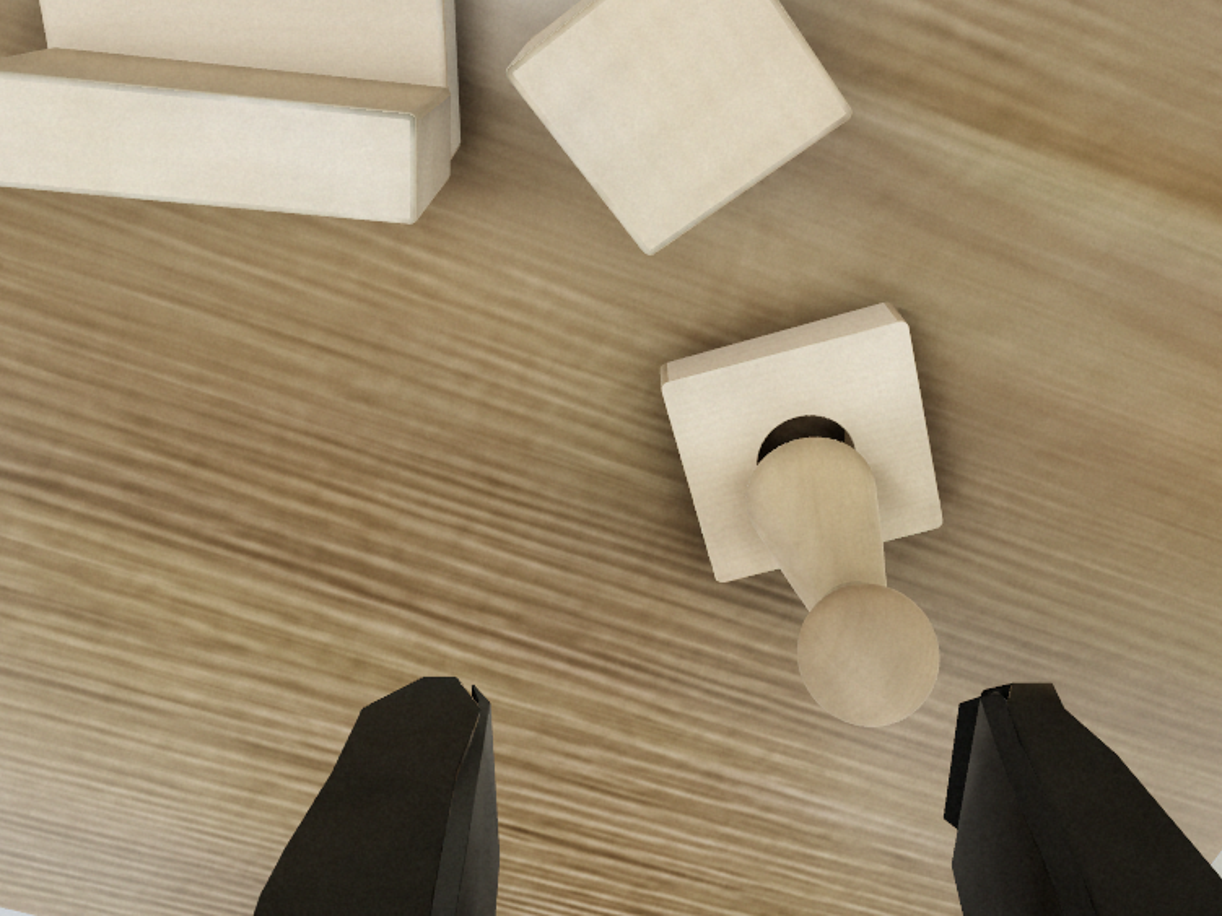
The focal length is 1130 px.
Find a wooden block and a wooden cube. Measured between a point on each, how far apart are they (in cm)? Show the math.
Wooden block: pixel (384, 143), depth ~ 15.2 cm
Wooden cube: pixel (707, 30), depth ~ 13.2 cm
Gap in the image plane ~ 4.3 cm
Depth gap = 15.2 - 13.2 = 2.0 cm
Straight-line distance = sqrt(gap in the image plane**2 + depth gap**2) = sqrt(4.3**2 + 2.0**2) = 4.7 cm
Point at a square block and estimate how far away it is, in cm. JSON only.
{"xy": [825, 376], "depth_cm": 20.2}
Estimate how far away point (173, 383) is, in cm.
21.0
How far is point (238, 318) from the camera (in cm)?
20.6
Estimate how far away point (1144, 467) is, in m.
0.223
